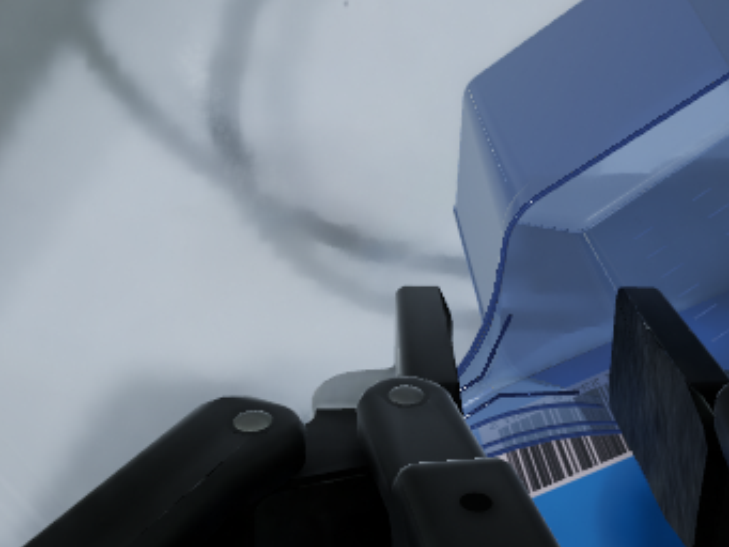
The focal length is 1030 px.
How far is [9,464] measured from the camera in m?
0.27

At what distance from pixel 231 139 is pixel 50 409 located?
88 mm

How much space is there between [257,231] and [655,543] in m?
0.11

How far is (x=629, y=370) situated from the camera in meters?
0.16

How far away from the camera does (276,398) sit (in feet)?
0.88

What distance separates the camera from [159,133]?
8.71 inches

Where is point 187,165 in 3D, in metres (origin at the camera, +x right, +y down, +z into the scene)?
(-0.039, -0.024, 0.227)

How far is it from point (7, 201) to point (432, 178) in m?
0.10

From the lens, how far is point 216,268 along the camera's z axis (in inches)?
9.57

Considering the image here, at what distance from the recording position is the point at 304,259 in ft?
0.80

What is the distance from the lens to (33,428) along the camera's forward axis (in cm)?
26.4

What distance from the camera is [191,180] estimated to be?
229 mm

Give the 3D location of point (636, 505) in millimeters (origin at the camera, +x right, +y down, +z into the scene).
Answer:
(60, 51, 231)

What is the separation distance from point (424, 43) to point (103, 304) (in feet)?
0.32

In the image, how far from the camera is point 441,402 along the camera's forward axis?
0.403ft

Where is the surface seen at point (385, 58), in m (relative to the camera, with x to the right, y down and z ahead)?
(0.005, -0.046, 0.217)
